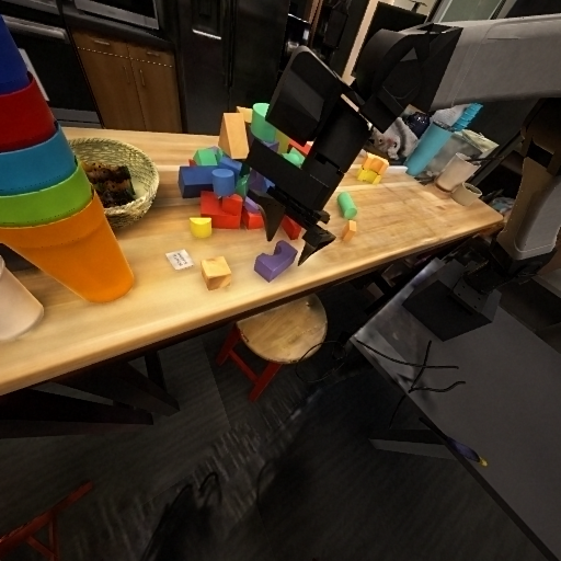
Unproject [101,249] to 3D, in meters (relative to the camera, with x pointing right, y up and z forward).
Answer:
(-0.197, 0.034, 0.227)

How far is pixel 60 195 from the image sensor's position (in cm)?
16.8

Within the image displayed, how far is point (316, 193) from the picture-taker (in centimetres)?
19.5

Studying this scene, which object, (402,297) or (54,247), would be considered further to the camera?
(402,297)

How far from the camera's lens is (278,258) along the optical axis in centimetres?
36.9

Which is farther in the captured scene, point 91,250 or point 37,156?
point 91,250

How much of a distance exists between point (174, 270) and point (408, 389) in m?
0.555

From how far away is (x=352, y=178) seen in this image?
0.731 metres

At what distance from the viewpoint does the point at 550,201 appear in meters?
0.304

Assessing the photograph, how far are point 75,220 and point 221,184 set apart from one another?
22.2 centimetres

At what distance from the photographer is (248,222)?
0.432 m

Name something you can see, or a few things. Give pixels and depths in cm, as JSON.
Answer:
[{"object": "purple block", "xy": [265, 267], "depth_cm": 35.7}, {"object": "teal blue cup", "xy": [24, 171], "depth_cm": 14.4}]

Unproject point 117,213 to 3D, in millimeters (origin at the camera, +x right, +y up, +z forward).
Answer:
(-254, 105, 322)

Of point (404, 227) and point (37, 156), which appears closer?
point (37, 156)

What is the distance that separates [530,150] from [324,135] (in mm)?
304

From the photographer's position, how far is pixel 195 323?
32.0 cm

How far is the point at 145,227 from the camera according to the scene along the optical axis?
38.2 cm

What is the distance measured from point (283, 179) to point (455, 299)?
517 mm
